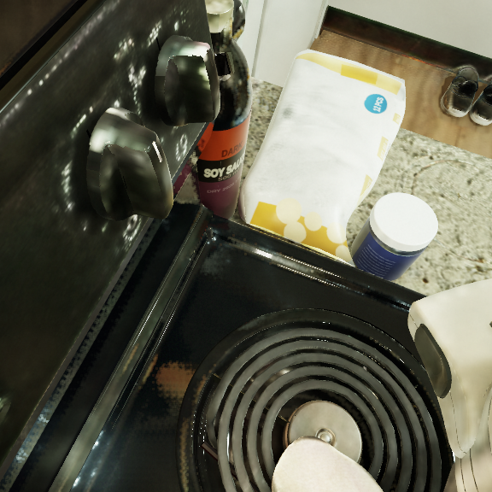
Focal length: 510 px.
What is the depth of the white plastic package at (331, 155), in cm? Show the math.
True size ≈ 13.7 cm
Edge pixels: (267, 131), (379, 173)
Apparent size = √((379 - 267)² + (173 - 131)²) = 120 px
Distance = focal length × true size / apparent size = 510 × 13.7 / 120 = 58.2 cm
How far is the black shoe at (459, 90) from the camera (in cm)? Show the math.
True size ≈ 10.5 cm
Edge pixels: (450, 84), (473, 99)
Apparent size = √((473 - 450)² + (99 - 84)²) = 27 px
Distance = focal length × true size / apparent size = 510 × 10.5 / 27 = 198.3 cm
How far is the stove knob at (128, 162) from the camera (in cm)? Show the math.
True size ≈ 5.5 cm
Edge pixels: (126, 109), (131, 216)
Apparent size = √((131 - 126)² + (216 - 109)²) = 107 px
Distance = focal length × true size / apparent size = 510 × 5.5 / 107 = 26.2 cm
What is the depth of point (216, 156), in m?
0.474
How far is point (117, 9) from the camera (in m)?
0.240
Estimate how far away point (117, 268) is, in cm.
30.0
